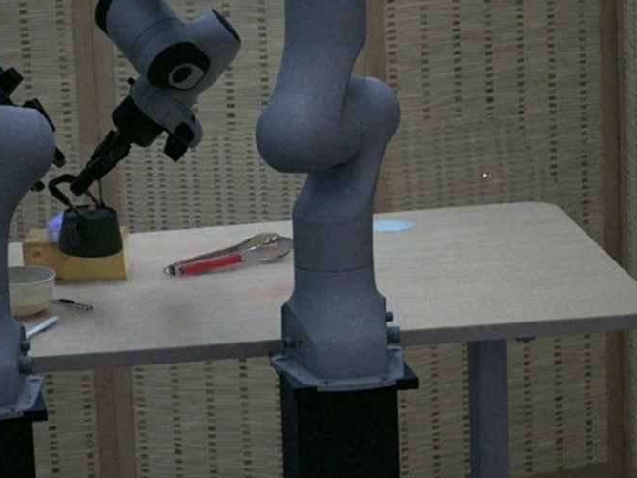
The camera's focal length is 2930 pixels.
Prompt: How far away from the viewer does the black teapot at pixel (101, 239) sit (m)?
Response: 4.35 metres

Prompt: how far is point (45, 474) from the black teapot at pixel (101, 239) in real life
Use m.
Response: 1.24 metres

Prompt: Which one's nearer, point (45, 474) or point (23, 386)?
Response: point (23, 386)

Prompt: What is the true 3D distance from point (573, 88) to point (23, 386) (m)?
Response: 1.78 metres

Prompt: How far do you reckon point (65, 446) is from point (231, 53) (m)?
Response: 1.40 metres

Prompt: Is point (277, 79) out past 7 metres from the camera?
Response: no

